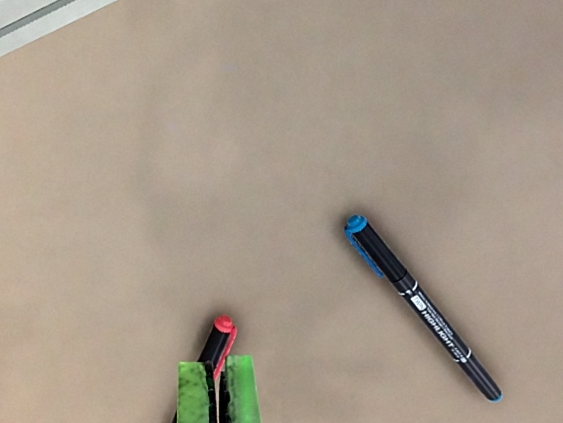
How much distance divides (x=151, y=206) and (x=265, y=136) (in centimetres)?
6.8

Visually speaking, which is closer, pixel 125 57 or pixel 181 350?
pixel 125 57

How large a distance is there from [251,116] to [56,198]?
4.24 inches

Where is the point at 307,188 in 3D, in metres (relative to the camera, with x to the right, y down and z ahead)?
(0.012, -0.013, 0.233)

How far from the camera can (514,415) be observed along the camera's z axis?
296mm

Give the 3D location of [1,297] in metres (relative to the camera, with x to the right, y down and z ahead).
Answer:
(-0.151, 0.046, 0.226)

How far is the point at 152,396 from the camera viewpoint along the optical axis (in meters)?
0.258

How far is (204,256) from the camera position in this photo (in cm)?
23.6

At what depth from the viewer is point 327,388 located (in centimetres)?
27.3

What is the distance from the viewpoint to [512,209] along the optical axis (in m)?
0.254

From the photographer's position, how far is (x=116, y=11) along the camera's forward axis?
19.1cm

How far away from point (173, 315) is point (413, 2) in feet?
0.649

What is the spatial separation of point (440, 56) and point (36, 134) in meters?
0.200

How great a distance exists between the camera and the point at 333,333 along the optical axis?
0.262 m

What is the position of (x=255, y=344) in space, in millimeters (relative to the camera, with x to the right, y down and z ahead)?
(-17, 72, 257)

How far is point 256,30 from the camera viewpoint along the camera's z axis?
204 mm

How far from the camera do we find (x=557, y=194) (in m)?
0.255

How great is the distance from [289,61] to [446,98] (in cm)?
7.9

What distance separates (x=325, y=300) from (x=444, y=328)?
2.39 inches
